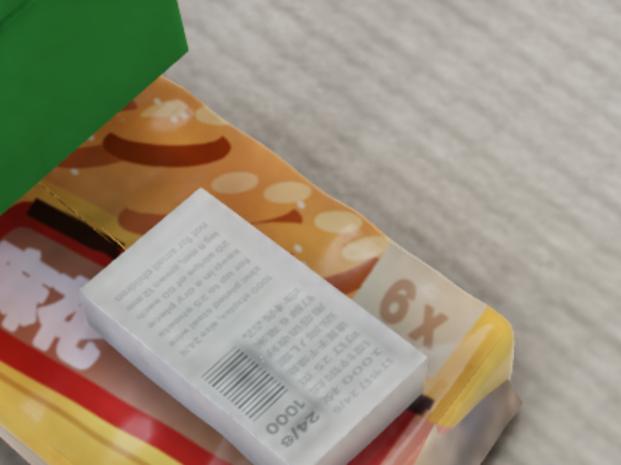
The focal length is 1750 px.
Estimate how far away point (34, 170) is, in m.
0.302
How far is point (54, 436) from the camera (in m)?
0.308
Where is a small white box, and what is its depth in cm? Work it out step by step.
Pixel: (167, 313)
Edge pixels: (136, 241), (374, 438)
Apparent span = √((374 - 136)² + (438 - 241)²) = 309 px
Physical span ≈ 5.5 cm
Distance from the camera = focal length × physical span / apparent span = 1750 × 5.5 / 309 = 31.1 cm
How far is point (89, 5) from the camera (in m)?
0.287
